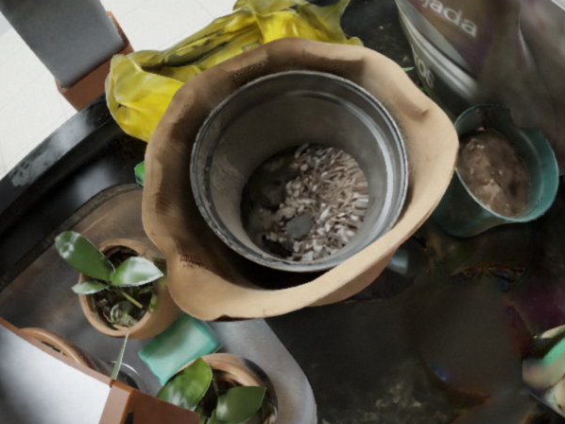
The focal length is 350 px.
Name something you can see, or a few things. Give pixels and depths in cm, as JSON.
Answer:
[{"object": "dark grey pot", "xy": [289, 106], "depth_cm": 20.3}, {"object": "teal pot", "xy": [452, 212], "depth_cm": 25.1}]

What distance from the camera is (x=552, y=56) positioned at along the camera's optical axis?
185mm

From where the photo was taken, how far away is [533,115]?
207mm

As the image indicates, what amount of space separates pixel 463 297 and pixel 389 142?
172mm

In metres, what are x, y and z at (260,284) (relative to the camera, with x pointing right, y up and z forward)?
(-0.015, -0.049, 0.233)

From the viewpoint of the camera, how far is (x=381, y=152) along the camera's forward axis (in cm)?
18.6

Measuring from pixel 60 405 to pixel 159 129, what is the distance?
13.5cm

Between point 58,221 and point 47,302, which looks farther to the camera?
point 47,302

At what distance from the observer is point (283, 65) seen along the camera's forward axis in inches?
7.47

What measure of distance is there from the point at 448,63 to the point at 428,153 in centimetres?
12.9

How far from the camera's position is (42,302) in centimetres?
38.1

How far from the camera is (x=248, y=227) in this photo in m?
0.22

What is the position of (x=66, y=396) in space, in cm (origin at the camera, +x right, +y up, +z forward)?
(-5.7, -4.7, 7.0)

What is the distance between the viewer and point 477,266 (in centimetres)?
27.3

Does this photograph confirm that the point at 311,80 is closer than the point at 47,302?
Yes

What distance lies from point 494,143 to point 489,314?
0.15 meters

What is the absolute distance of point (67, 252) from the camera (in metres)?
0.30

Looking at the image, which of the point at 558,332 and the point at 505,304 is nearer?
the point at 558,332
